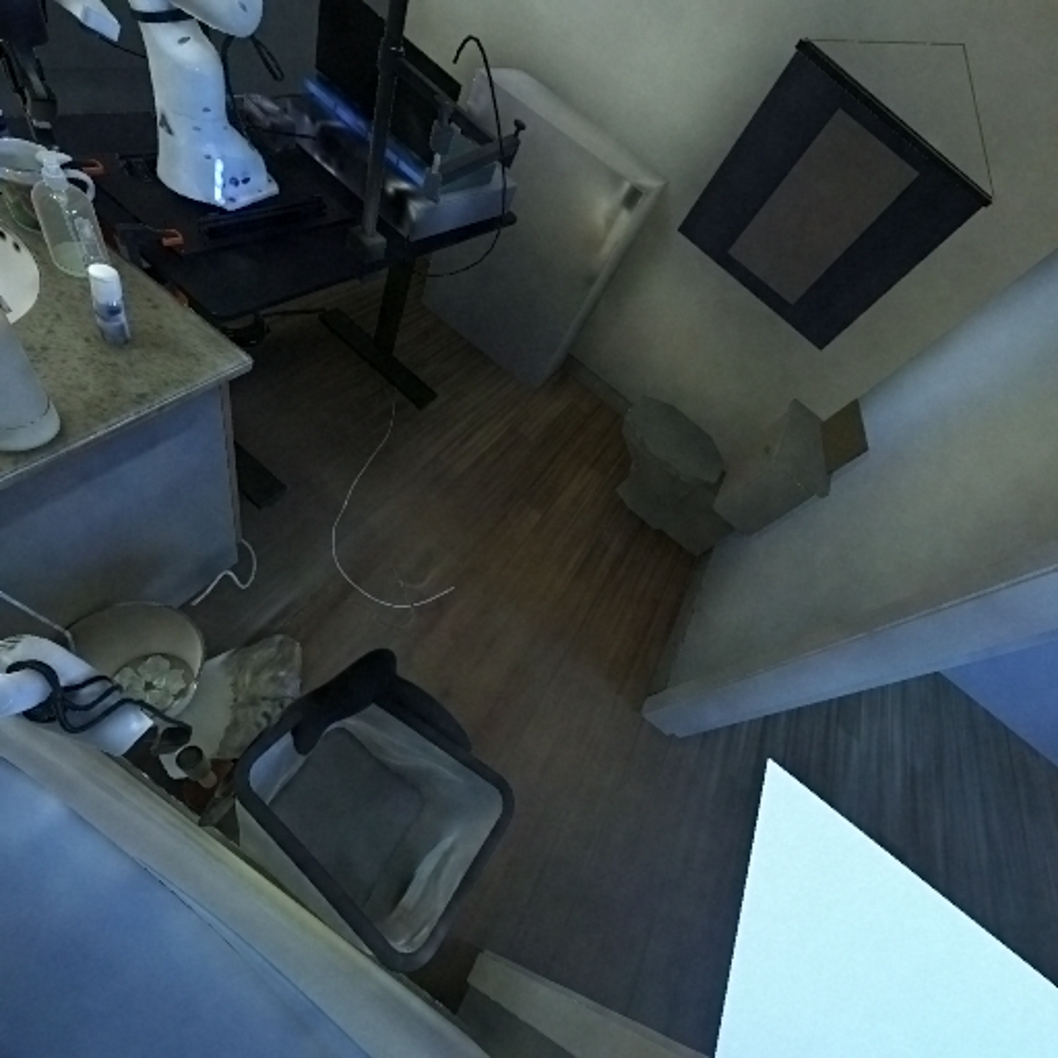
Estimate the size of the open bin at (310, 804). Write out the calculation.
Real size: about 42.1 cm
Edges: (272, 720), (477, 878)
Size in the image = sqrt((477 - 272)^2 + (878 - 720)^2) = 259 px
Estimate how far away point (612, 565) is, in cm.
213.3
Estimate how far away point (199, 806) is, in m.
1.16
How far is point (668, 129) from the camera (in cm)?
185.6
